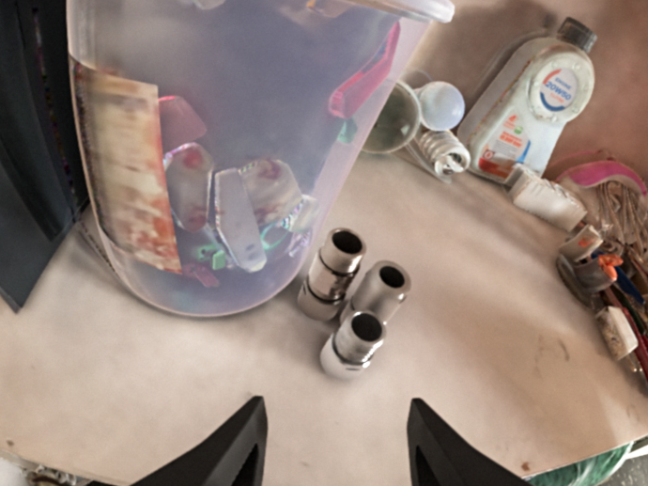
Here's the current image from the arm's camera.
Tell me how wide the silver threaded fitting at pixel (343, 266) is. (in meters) 0.024
